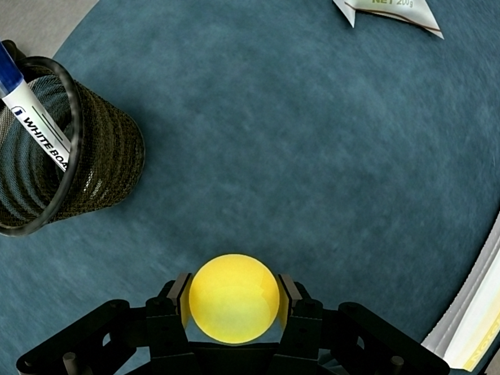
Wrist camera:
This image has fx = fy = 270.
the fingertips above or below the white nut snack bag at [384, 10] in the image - below
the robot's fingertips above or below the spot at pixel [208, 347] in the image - above
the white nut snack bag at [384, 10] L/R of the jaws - right
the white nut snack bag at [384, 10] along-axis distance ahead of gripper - 46 mm
